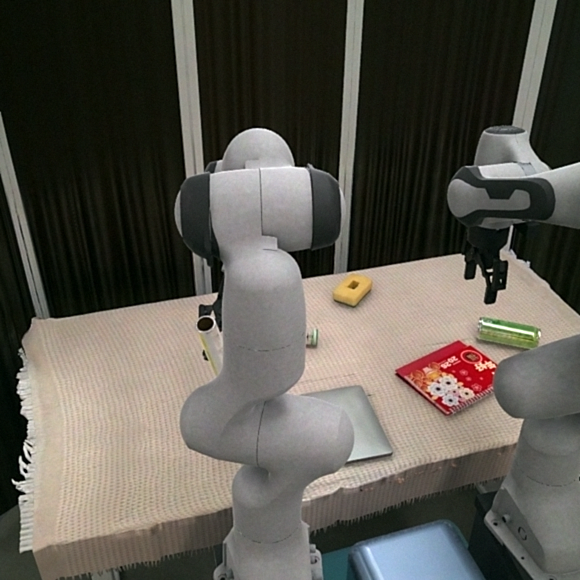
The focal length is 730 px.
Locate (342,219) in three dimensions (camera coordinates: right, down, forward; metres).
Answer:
(0.067, -0.090, 0.932)

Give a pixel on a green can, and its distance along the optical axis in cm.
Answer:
(488, 333), 177.1 cm

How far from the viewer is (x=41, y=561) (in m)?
1.327

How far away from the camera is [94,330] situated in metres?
1.830

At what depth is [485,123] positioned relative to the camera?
6.807 feet

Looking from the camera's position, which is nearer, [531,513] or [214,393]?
[214,393]

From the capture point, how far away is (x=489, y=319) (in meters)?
1.786

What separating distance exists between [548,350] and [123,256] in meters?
1.373

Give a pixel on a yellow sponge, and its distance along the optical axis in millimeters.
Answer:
(346,294), 1908 millimeters

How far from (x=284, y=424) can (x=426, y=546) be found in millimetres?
450

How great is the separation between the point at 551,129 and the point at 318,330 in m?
0.911

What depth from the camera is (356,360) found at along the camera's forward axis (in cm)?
173.7

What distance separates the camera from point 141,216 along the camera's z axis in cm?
208.4

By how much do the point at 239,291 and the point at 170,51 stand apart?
1.181 metres

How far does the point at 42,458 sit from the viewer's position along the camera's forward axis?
4.860 feet

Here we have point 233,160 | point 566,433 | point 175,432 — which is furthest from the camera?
point 175,432

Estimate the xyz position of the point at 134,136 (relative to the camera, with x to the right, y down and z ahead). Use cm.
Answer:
(-41.9, -41.3, 195.7)

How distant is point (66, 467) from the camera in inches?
57.56

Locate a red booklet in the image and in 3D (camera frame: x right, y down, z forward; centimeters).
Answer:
(430,377), at (32.2, 20.0, 166.8)

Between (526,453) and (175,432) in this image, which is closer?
(526,453)
